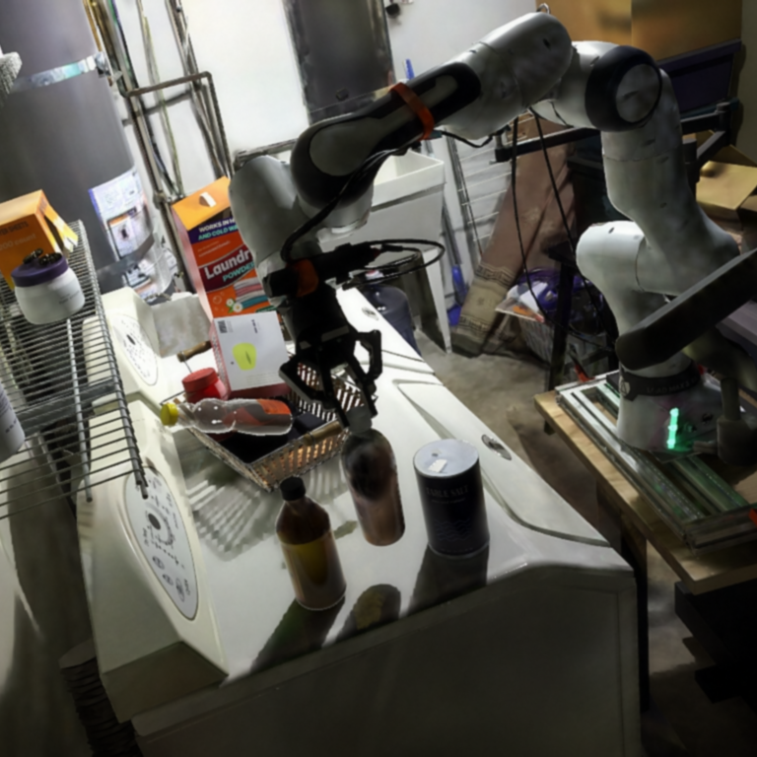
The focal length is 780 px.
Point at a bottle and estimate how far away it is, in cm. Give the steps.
Location: (304, 535)
Endpoints: (284, 560), (336, 545)
Span in the image = √((336 - 284)² + (560 - 545)²) = 54 px
True span ≈ 6.8 cm
Distance from the camera = focal length × true span / span in the image = 780 × 6.8 / 54 = 98.2 cm
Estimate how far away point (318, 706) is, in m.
0.99
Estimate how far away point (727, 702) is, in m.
1.77
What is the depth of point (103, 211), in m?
2.14
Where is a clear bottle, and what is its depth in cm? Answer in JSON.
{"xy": [237, 418], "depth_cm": 130.6}
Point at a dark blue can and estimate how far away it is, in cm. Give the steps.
Location: (454, 521)
Endpoints: (443, 439), (460, 558)
Span in the image = √((460 - 443)² + (558 - 439)²) = 120 px
True span ≈ 15.9 cm
Distance from the camera = focal length × true span / span in the image = 780 × 15.9 / 120 = 103.3 cm
